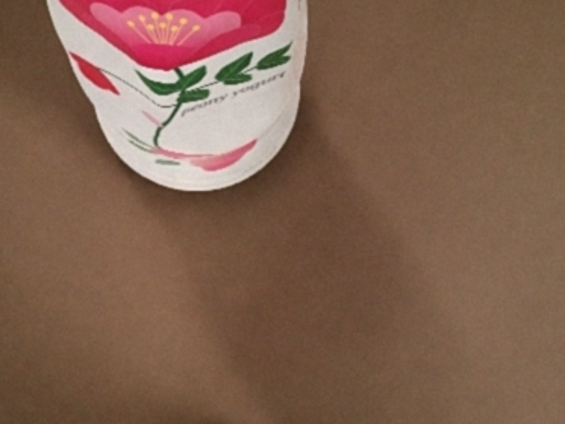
[request] Could you estimate how far the point at <403, 221> is from the camera in cm?
[reply] ~36.3 centimetres
[request] Using depth, how far is the point at <509, 84> from the point at <224, 14> in cm?
[reply] ~18.3 centimetres
[request] What's the depth to the point at <509, 84> in cm?
[reply] ~37.2 centimetres
[request] Is the point at <68, 29> less than 40 centimetres out from the lens? Reply YES or NO.
[reply] YES
[request] Which one is closer to the lens, the point at <224, 14> or the point at <549, 100>, in this image?
[reply] the point at <224, 14>
